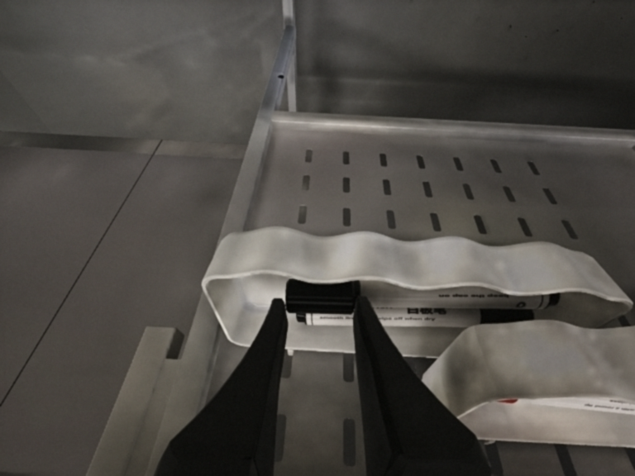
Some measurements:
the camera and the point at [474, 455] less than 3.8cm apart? no
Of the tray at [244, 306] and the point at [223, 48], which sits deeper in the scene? Farther: the point at [223, 48]
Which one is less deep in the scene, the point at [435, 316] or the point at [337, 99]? It looks like the point at [435, 316] is nearer.
